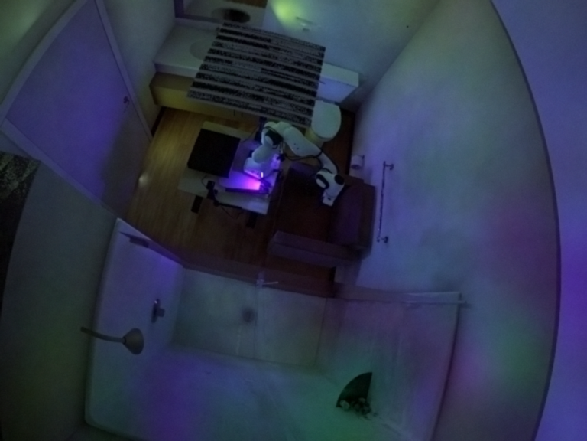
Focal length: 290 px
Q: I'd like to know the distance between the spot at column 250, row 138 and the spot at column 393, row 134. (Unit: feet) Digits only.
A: 4.1
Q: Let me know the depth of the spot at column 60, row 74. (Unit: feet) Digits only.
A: 3.7
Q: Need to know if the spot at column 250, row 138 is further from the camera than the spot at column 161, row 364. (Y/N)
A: Y.
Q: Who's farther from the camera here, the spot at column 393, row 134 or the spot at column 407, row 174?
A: spot at column 393, row 134
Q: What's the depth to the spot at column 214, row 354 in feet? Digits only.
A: 8.2
